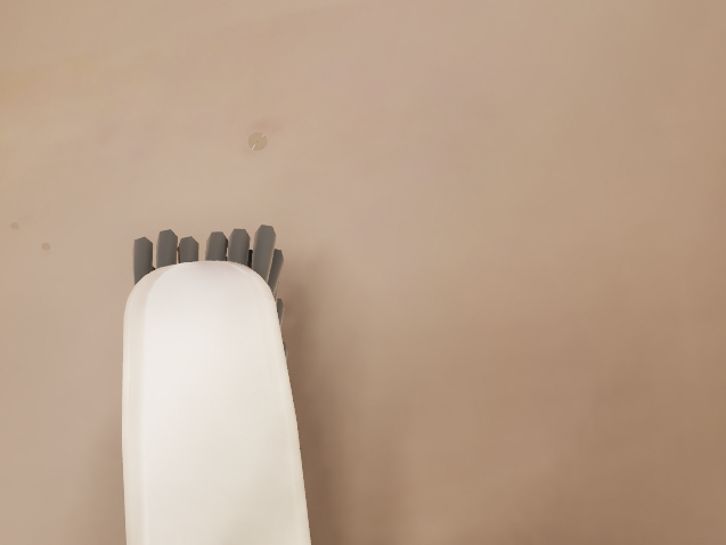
Going straight from the white brush at (203, 476) to point (413, 377) covers 102 mm.
Going straight from point (147, 367) to point (157, 389) covers 5 mm.
Going straight from point (84, 277) to point (447, 320) covers 109 mm.
Going straight from point (531, 25) to point (545, 30) covers 4 mm.
Point (147, 367) appears at a camera distance of 150 mm.
Judging by eye, point (531, 25) is 268 mm from the camera.
The z-distance from the camera to point (413, 377) is 237 mm.
